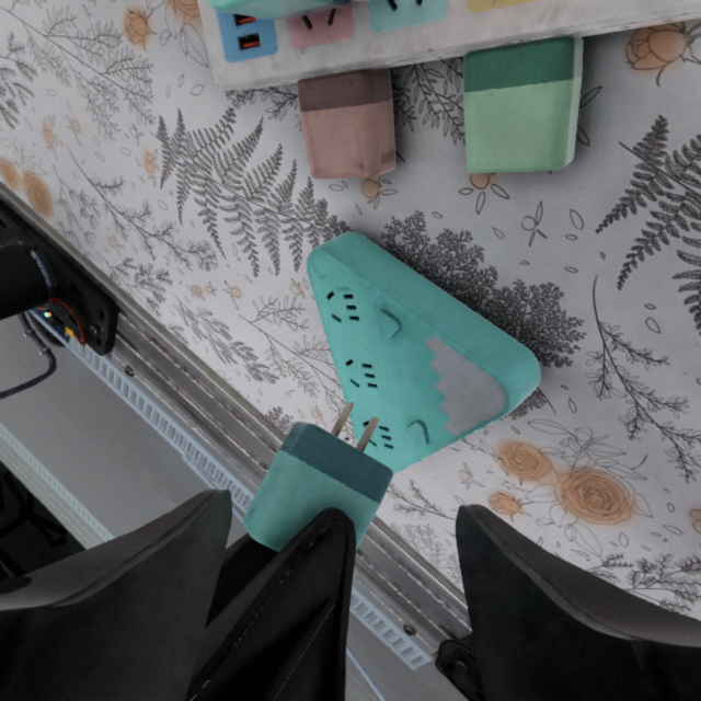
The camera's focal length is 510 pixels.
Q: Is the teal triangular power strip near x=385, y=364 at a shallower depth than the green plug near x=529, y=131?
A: no
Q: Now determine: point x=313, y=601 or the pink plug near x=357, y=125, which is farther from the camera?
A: pink plug near x=357, y=125
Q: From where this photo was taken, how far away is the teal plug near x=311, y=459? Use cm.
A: 18.6
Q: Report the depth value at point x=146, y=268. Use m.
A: 0.418
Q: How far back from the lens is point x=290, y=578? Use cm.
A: 17.5
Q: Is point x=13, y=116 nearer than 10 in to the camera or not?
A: no
